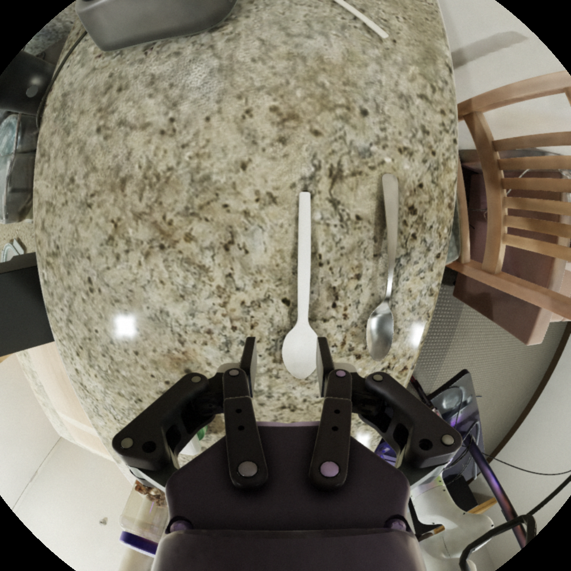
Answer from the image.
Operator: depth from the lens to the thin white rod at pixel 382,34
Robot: Approx. 133 mm.
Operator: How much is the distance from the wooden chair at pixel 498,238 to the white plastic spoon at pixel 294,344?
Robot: Approx. 592 mm.
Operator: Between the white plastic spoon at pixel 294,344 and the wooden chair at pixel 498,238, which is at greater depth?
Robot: The wooden chair.
